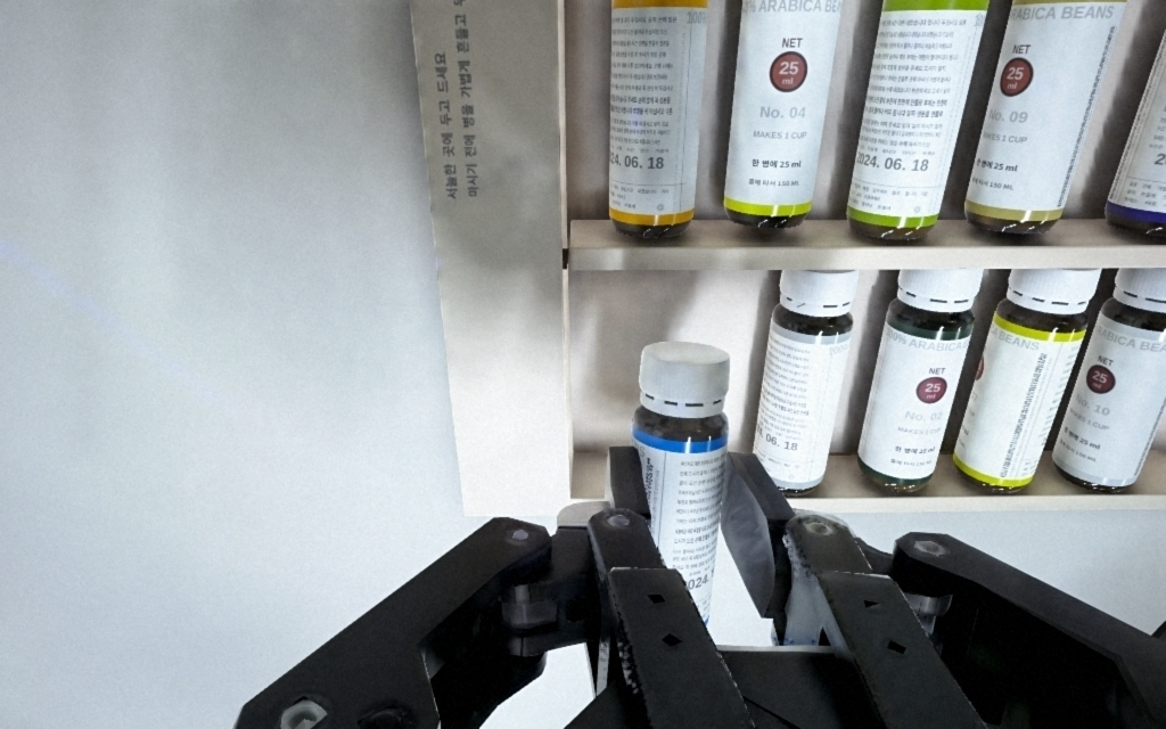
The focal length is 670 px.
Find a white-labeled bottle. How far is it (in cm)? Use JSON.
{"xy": [820, 355], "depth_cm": 19.9}
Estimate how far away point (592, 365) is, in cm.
22.8
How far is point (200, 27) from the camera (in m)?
0.184
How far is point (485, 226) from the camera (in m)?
0.181
